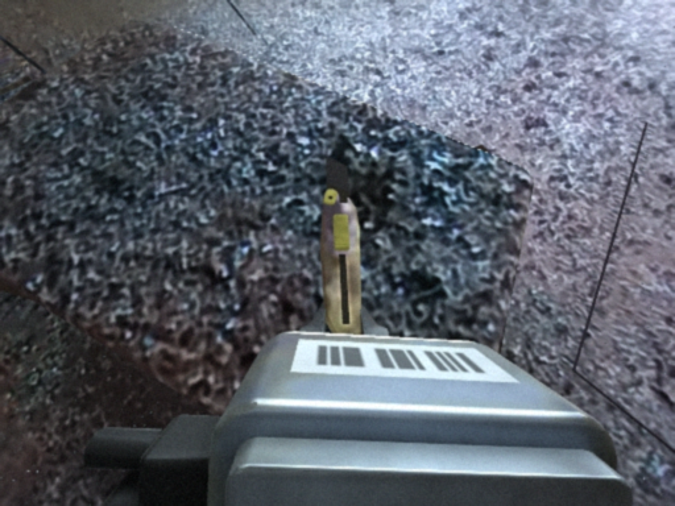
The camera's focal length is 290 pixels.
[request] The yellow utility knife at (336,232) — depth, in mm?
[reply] Roughly 190 mm from the viewpoint.
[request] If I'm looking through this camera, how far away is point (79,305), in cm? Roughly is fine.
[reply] The depth is 19 cm.
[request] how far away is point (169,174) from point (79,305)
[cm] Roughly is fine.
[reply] Close to 11 cm.
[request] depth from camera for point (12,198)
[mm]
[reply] The depth is 229 mm.
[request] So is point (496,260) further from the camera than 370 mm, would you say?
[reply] No
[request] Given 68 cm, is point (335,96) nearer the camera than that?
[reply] Yes
